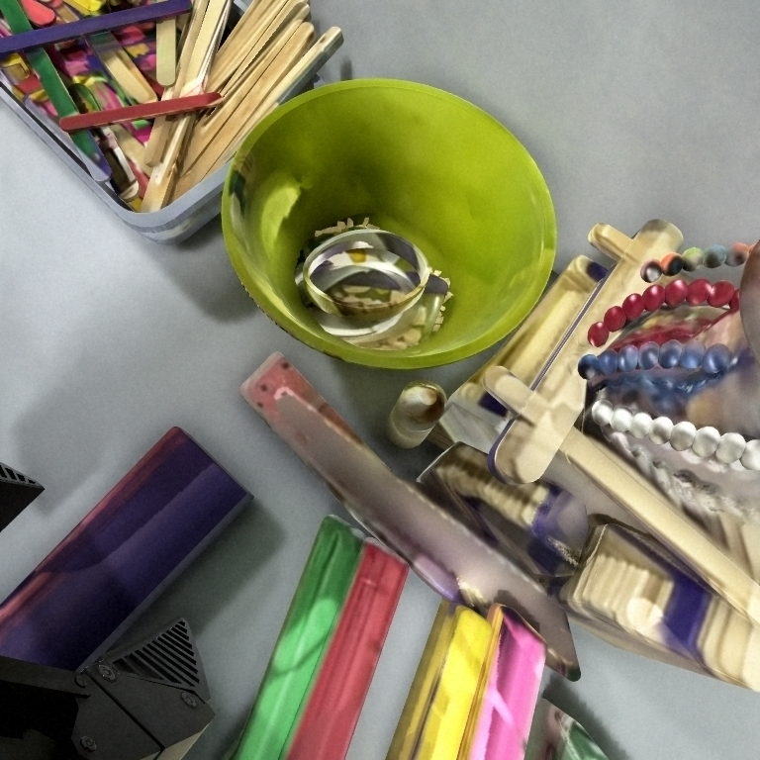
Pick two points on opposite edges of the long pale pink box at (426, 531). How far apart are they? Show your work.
Physical size ~ 17.4 cm
Edge pixels: (249, 378), (578, 663)
Size in pixels = sqrt((578 - 249)**2 + (663 - 378)**2) = 435 px
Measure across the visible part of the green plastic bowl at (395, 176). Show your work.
Physical size ~ 13.3 cm
Edge pixels: (228, 170), (549, 277)
Size in pixels = sqrt((549 - 228)**2 + (277 - 170)**2) = 338 px
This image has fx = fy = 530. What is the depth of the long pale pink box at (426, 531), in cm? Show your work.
Depth = focal length * physical size / size in pixels = 530 * 17.4 / 435 = 21.2 cm
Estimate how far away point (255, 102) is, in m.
0.24
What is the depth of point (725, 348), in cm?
12.7
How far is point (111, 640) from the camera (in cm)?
19.9
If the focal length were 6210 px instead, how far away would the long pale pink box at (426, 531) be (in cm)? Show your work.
Depth = focal length * physical size / size in pixels = 6210 * 17.4 / 435 = 248.4 cm
